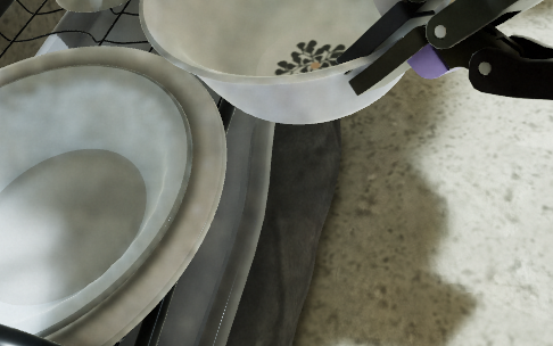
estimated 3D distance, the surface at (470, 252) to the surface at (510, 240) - 1.0 inches
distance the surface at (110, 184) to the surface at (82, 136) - 1.8 inches
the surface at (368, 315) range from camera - 12.5 inches
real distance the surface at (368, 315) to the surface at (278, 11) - 7.4 inches
